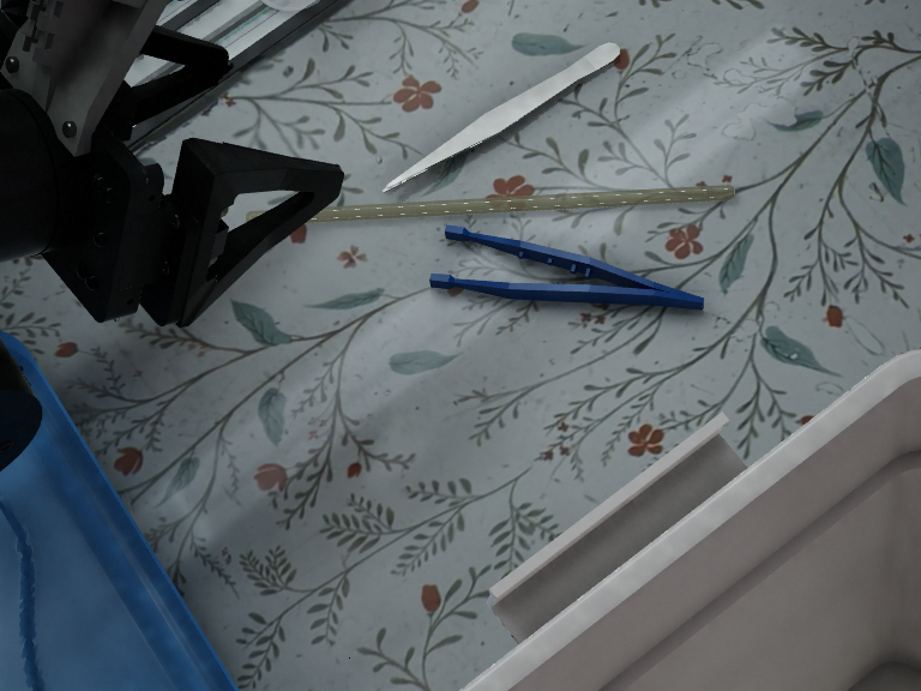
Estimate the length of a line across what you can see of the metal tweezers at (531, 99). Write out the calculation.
Physical span ≈ 11.6 cm
Opposite edges: (386, 186), (619, 48)
Span in the image = sqrt((619 - 386)^2 + (186 - 48)^2) = 271 px
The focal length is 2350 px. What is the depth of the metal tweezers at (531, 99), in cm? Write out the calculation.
Depth = focal length * physical span / span in the image = 2350 * 11.6 / 271 = 100.6 cm
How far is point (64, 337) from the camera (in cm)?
93.2
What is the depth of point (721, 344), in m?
0.909
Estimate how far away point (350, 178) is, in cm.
95.7
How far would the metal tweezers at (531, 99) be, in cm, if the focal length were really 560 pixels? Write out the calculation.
Depth = focal length * physical span / span in the image = 560 * 11.6 / 271 = 24.0 cm
